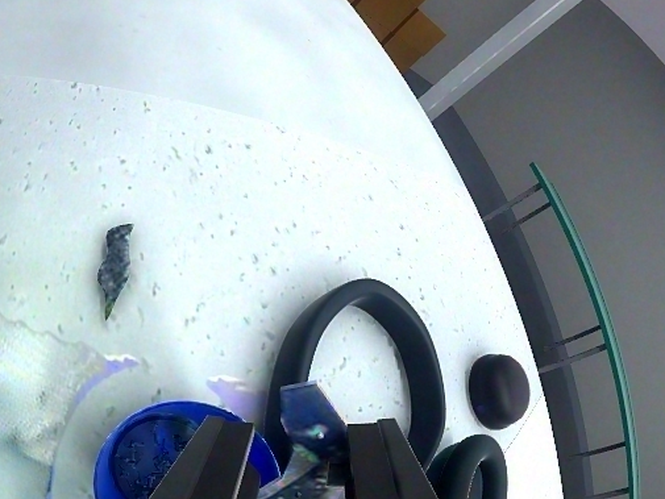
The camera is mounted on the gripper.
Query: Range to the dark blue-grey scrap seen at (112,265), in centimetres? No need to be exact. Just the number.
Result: 13
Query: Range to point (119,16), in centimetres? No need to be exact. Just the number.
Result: 20
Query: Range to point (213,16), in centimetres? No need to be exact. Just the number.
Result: 29
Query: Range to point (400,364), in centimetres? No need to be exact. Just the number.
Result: 24
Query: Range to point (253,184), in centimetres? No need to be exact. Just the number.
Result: 22
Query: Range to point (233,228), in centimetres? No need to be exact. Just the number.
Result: 20
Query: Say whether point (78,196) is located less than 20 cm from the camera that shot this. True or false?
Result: True.
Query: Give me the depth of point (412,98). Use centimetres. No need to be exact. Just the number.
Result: 58
